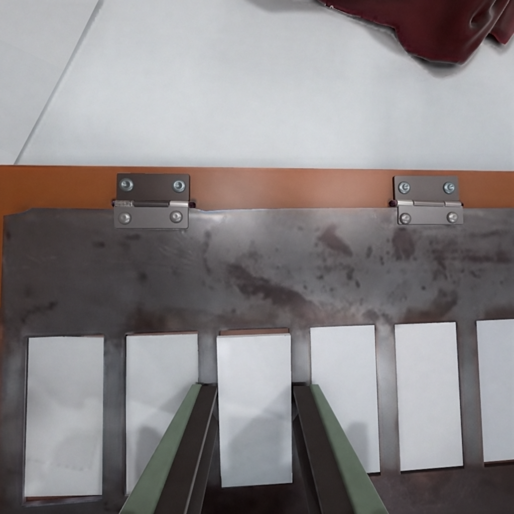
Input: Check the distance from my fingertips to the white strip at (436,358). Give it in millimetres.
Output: 99 mm.
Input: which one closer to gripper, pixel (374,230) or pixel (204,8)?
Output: Pixel (374,230).
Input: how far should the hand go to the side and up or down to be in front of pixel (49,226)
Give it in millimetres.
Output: Left by 100 mm, up by 85 mm.
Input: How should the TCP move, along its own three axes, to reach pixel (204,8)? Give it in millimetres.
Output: Left by 32 mm, up by 219 mm, forward by 51 mm.
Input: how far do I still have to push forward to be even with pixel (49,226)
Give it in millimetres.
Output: 12 mm.
